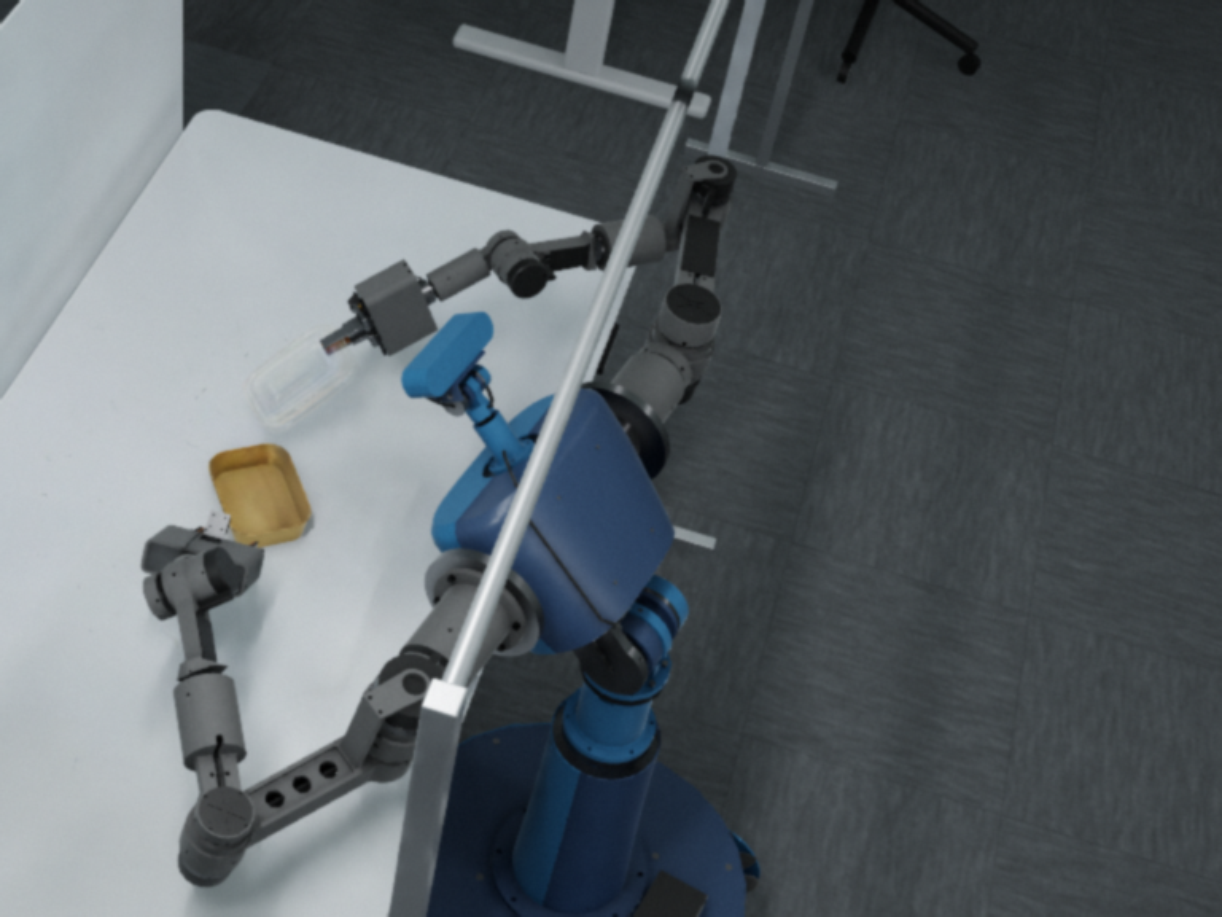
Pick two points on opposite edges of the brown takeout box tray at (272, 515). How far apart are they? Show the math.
Physical size ≈ 11.7 cm
Edges: (223, 509), (300, 480)
Size in the image = sqrt((300 - 223)^2 + (509 - 480)^2) = 82 px
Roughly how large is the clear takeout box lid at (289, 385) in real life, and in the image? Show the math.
Physical size ≈ 16.9 cm
Edges: (253, 412), (346, 343)
Size in the image = sqrt((346 - 253)^2 + (412 - 343)^2) = 116 px
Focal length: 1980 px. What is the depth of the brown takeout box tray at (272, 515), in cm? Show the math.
Depth = focal length * physical size / size in the image = 1980 * 11.7 / 82 = 282.5 cm
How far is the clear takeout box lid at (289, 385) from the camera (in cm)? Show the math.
Depth = focal length * physical size / size in the image = 1980 * 16.9 / 116 = 288.5 cm
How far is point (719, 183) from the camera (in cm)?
291.9
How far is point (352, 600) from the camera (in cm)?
275.9
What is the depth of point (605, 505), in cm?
257.2
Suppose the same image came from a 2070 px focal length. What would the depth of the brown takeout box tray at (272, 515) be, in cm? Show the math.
Depth = focal length * physical size / size in the image = 2070 * 11.7 / 82 = 295.4 cm
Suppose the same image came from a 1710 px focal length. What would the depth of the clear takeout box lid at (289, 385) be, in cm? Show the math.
Depth = focal length * physical size / size in the image = 1710 * 16.9 / 116 = 249.1 cm
